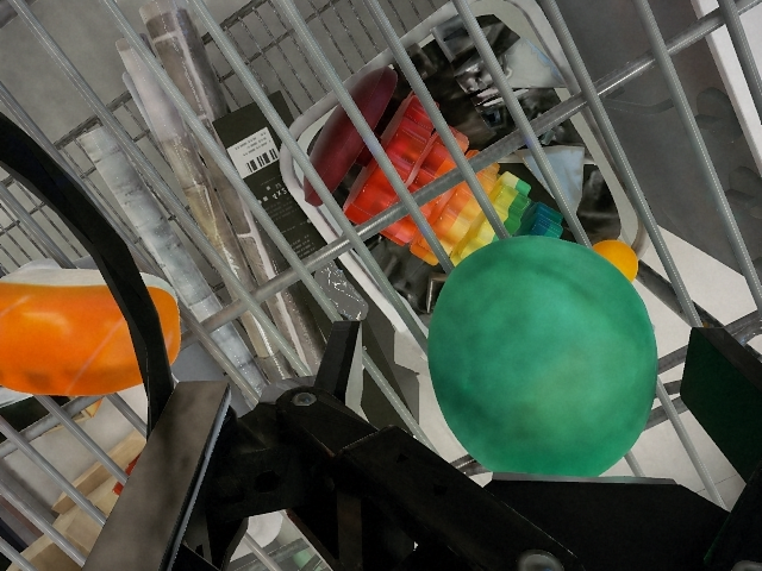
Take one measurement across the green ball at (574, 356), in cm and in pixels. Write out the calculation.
Actual size ≈ 5.6 cm
Endpoints: (427, 348), (658, 361)
Size in the image = √((658 - 427)² + (361 - 348)²) = 231 px
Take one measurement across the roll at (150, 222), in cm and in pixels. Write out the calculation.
Actual size ≈ 3.8 cm
Endpoints: (137, 231), (164, 214)
Size in the image = √((164 - 137)² + (231 - 214)²) = 32 px
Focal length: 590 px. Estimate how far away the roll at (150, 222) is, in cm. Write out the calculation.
Distance = focal length × actual size / size in the image = 590 × 3.8 / 32 = 70.1 cm
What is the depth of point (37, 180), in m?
0.076
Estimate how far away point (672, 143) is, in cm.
61.5
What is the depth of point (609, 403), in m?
0.131
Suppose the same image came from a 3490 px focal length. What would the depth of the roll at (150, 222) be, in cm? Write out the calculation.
Distance = focal length × actual size / size in the image = 3490 × 3.8 / 32 = 414.4 cm
